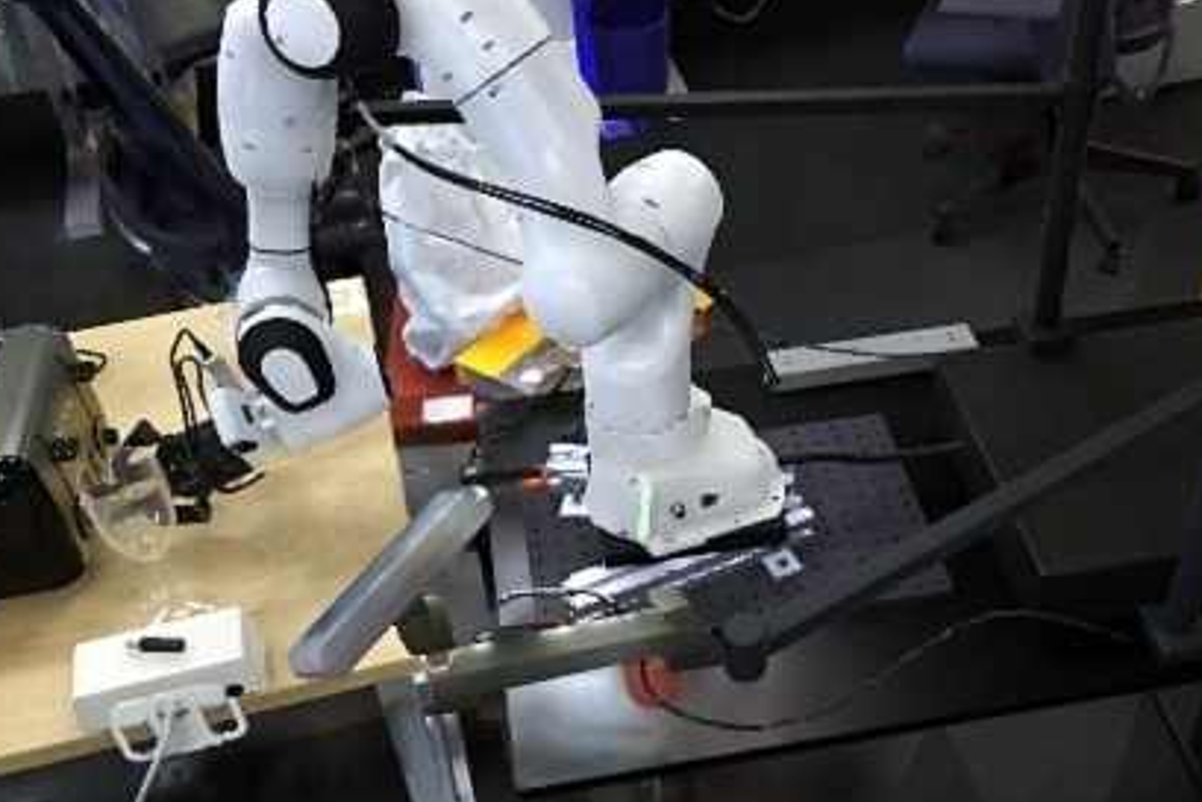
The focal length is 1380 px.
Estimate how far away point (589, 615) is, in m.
1.490
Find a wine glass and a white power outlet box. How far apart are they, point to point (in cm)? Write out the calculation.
Wine glass: pixel (110, 486), depth ~ 142.1 cm
White power outlet box: pixel (154, 685), depth ~ 138.2 cm
Difference in the image plane ~ 21.0 cm
Depth difference = 142.1 - 138.2 = 3.9 cm
Distance = sqrt(difference in the image plane**2 + depth difference**2) = sqrt(21.0**2 + 3.9**2) = 21.4 cm
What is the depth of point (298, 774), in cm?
226.0
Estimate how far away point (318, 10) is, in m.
1.157
